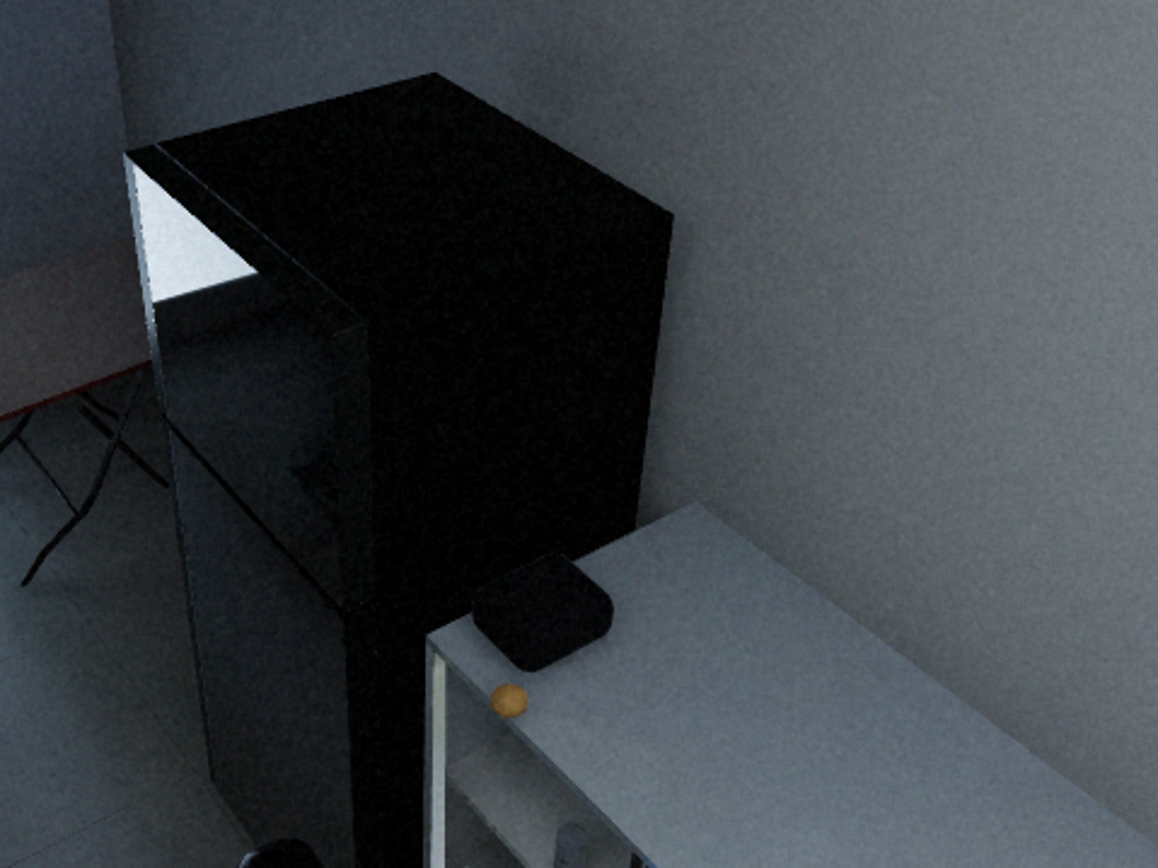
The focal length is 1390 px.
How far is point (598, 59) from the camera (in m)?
2.329
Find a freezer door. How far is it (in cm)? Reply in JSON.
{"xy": [240, 349], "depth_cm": 214.3}
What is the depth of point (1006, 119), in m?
1.736
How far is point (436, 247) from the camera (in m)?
2.058
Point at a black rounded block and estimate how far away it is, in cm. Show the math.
Position in the image: (535, 615)
Edges: (488, 639), (596, 585)
Size in pixels = √((596 − 488)² + (639 − 585)²) = 121 px
Real size ≈ 18.9 cm
Distance = focal length × real size / size in pixels = 1390 × 18.9 / 121 = 217.1 cm
